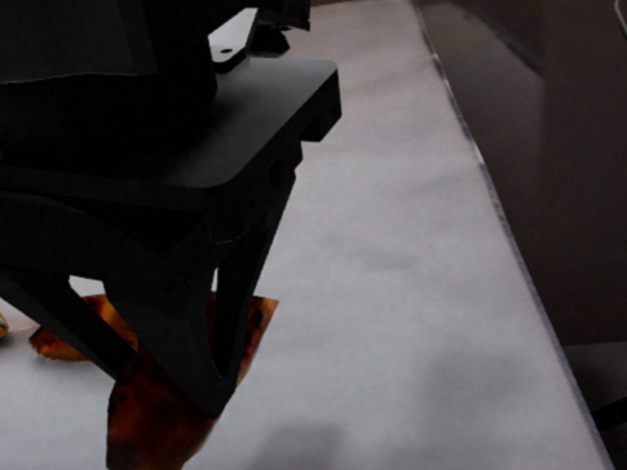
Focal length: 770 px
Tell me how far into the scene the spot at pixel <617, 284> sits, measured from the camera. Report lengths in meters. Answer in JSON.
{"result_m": 0.984}
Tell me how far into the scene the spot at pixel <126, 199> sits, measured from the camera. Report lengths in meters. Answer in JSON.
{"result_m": 0.156}
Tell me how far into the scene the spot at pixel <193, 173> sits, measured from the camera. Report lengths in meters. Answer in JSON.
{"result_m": 0.151}
